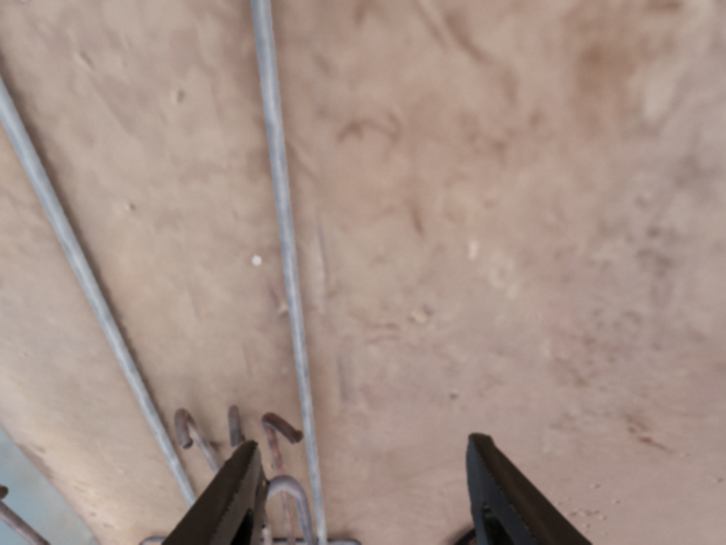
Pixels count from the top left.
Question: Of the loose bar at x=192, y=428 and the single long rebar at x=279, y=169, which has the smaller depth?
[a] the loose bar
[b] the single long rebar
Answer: b

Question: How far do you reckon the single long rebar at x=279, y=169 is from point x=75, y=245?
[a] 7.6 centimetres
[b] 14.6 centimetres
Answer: b

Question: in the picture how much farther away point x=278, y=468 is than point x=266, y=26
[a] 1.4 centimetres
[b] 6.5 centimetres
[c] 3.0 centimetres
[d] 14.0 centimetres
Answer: d

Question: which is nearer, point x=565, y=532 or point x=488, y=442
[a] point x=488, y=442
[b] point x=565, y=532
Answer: b

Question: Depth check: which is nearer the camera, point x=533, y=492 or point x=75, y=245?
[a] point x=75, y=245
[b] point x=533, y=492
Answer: b

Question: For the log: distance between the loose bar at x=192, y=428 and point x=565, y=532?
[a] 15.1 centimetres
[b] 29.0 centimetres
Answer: b

